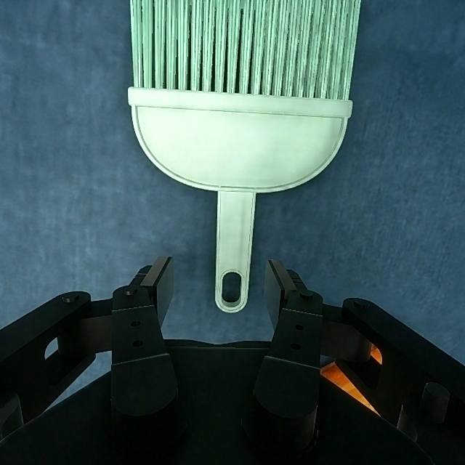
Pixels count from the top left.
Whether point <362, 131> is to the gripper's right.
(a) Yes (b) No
a
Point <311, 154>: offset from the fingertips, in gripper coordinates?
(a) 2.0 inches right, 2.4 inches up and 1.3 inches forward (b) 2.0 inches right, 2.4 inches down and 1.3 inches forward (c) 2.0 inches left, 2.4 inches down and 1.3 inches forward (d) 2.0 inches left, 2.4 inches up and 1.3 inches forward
a
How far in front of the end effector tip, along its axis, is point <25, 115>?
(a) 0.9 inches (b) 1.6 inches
b
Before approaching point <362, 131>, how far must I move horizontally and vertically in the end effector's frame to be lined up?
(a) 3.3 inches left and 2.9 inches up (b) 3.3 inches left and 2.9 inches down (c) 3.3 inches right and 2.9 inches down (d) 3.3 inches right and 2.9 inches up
d
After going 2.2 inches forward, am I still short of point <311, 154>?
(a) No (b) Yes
a
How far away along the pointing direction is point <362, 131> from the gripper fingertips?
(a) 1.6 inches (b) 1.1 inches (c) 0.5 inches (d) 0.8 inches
a
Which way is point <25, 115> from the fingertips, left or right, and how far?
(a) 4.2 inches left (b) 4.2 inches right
a
